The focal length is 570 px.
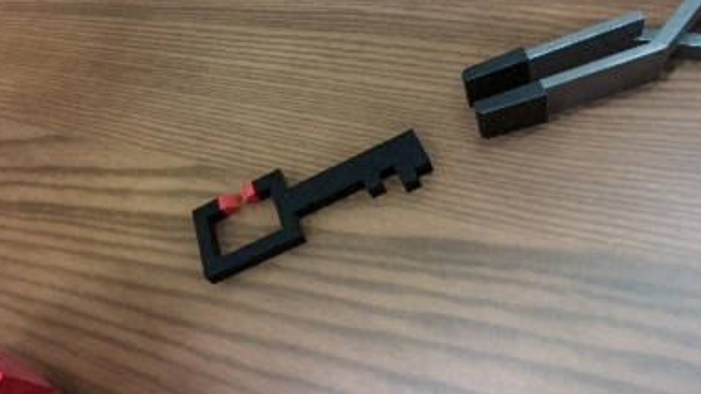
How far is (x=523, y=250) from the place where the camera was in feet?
0.608

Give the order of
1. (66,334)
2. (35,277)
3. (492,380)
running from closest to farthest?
(492,380) → (66,334) → (35,277)

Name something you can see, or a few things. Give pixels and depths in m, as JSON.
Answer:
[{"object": "black key", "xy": [323, 184], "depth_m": 0.210}]

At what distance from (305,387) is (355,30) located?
154 millimetres

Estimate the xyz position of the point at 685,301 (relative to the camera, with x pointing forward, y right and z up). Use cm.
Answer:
(16.6, 8.9, -2.8)

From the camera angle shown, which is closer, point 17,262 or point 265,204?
point 265,204

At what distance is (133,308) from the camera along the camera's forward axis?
0.218 metres

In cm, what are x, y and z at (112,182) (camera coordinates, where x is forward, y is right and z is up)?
(25.6, -11.2, 0.7)

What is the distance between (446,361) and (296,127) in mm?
112

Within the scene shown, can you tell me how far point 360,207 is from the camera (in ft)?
0.688

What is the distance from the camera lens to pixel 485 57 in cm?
22.5

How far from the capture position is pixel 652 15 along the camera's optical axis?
212 millimetres

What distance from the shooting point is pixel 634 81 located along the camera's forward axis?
19.7 cm

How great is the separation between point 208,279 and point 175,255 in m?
0.026

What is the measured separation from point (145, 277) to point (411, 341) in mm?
111

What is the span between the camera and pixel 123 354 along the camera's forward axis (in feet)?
0.688

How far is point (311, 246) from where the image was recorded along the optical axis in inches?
8.20

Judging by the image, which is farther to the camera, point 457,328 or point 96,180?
point 96,180
